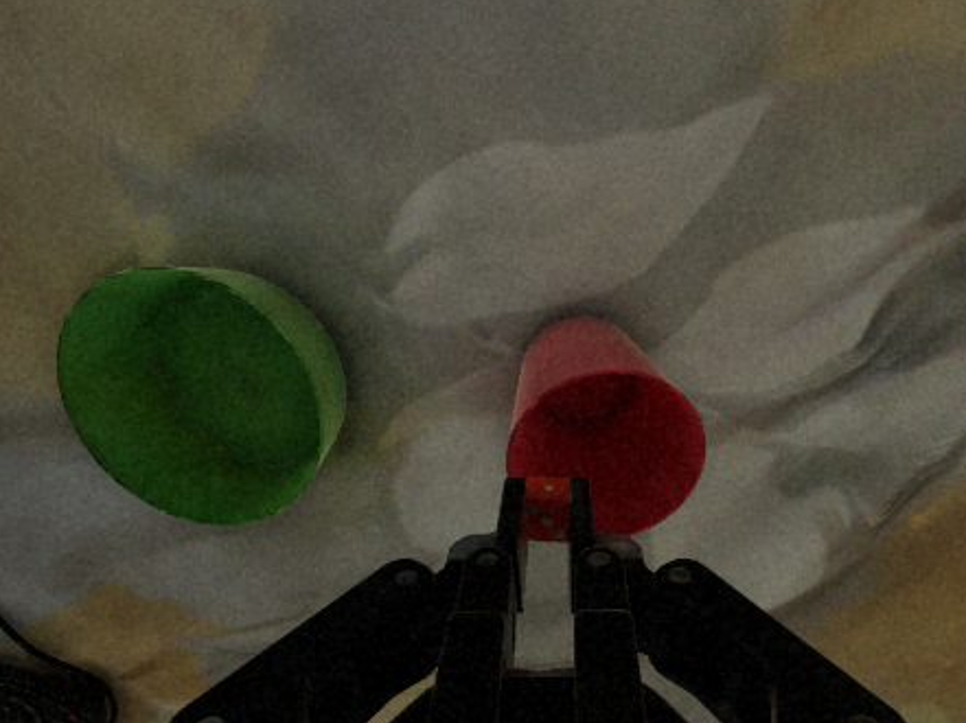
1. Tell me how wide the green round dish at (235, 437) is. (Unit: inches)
around 4.9 in
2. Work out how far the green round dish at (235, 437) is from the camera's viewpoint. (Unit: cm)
around 32.5 cm
